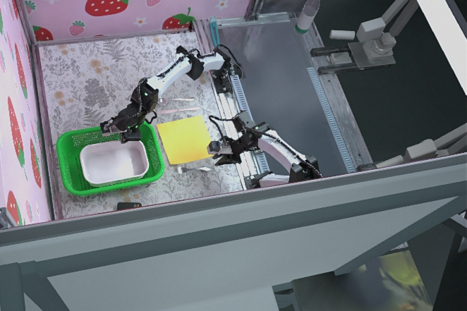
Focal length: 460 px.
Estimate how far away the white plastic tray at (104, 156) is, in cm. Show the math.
Physical size ≈ 24.6 cm
Opposite edges: (81, 168), (146, 155)
Size in pixels = √((146 - 81)² + (168 - 155)²) = 66 px
Depth = focal length × physical size / size in pixels = 460 × 24.6 / 66 = 171.5 cm
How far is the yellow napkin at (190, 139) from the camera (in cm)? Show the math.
Physical size ≈ 20.0 cm
Opposite edges: (163, 145), (209, 135)
Size in pixels = √((209 - 163)² + (145 - 135)²) = 47 px
Depth = focal length × physical size / size in pixels = 460 × 20.0 / 47 = 195.7 cm
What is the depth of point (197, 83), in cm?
200.2
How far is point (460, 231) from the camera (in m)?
1.243
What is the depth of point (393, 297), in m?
1.748
